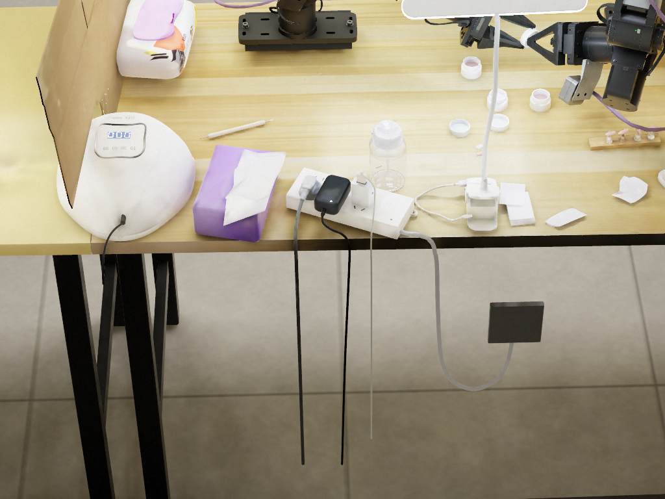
Q: How far from the camera would you say the black power adapter located at 339,191 is?
A: That's 9.7 feet.
Q: Can you tell if the purple tissue pack located at 242,175 is more than 20 feet away from the camera? True or false?
A: false
Q: distance from camera to the brown sheet located at 84,45?
A: About 9.8 feet from the camera.
Q: Checking: how far is the wet wipes pack located at 164,33 from the brown sheet located at 84,45?
A: 0.8 feet or so.
Q: Based on this photo, what's the distance between the purple tissue pack located at 242,175 and the white desk lamp located at 477,202?
A: It comes to 1.2 feet.
Q: Which sits in front relative to the camera, the spot at pixel 62,49 or the spot at pixel 577,277?
A: That would be the spot at pixel 62,49.
Q: dist the black power adapter located at 339,191 to the spot at pixel 62,49?
A: That's roughly 1.5 feet.
